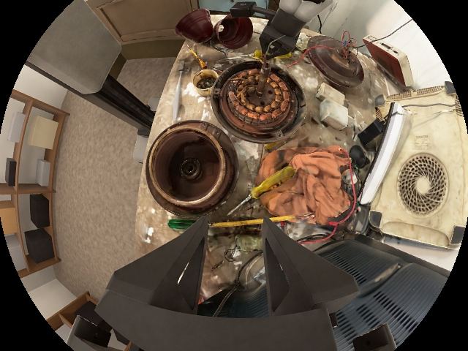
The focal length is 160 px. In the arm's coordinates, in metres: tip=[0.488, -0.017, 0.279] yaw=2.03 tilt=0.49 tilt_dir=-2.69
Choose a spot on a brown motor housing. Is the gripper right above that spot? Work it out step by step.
Brown motor housing: pixel (196, 189)
Going straight down, the gripper lands at: (235, 195)
Error right in the image ≈ -0.083 m
Error up in the image ≈ 0.011 m
Image right, in the arm's axes = (cos(yaw), sin(yaw)) = (cos(2.03), sin(2.03)) = (-0.443, 0.896)
Image up, in the arm's axes = (-sin(yaw), cos(yaw)) = (-0.896, -0.443)
Move = error right · image right + error up · image up = -0.083 · (-0.443, 0.896) + 0.011 · (-0.896, -0.443) = (0.027, -0.079) m
Target = tip + move = (0.488, -0.017) + (0.027, -0.079) = (0.515, -0.096) m
Distance to move = √(0.027² + (-0.079)²) = 0.083 m
Lined up (within 0.02 m)? 0.083 ≥ 0.02, so no
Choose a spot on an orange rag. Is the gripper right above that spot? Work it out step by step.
Orange rag: pixel (325, 195)
Going straight down, the gripper lands at: (235, 195)
Error right in the image ≈ 0.170 m
Error up in the image ≈ 0.005 m
Image right, in the arm's axes = (cos(yaw), sin(yaw)) = (cos(2.03), sin(2.03)) = (-0.443, 0.896)
Image up, in the arm's axes = (-sin(yaw), cos(yaw)) = (-0.896, -0.443)
Move = error right · image right + error up · image up = 0.170 · (-0.443, 0.896) + 0.005 · (-0.896, -0.443) = (-0.080, 0.150) m
Target = tip + move = (0.488, -0.017) + (-0.080, 0.150) = (0.408, 0.133) m
Distance to move = √((-0.080)² + 0.150²) = 0.170 m
Lined up (within 0.02 m)? 0.170 ≥ 0.02, so no
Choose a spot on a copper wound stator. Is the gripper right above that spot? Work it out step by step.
Copper wound stator: pixel (266, 92)
Going straight down, the gripper lands at: (235, 195)
Error right in the image ≈ 0.058 m
Error up in the image ≈ 0.205 m
Image right, in the arm's axes = (cos(yaw), sin(yaw)) = (cos(2.03), sin(2.03)) = (-0.443, 0.896)
Image up, in the arm's axes = (-sin(yaw), cos(yaw)) = (-0.896, -0.443)
Move = error right · image right + error up · image up = 0.058 · (-0.443, 0.896) + 0.205 · (-0.896, -0.443) = (-0.209, -0.039) m
Target = tip + move = (0.488, -0.017) + (-0.209, -0.039) = (0.279, -0.056) m
Distance to move = √((-0.209)² + (-0.039)²) = 0.213 m
Lined up (within 0.02 m)? 0.213 ≥ 0.02, so no
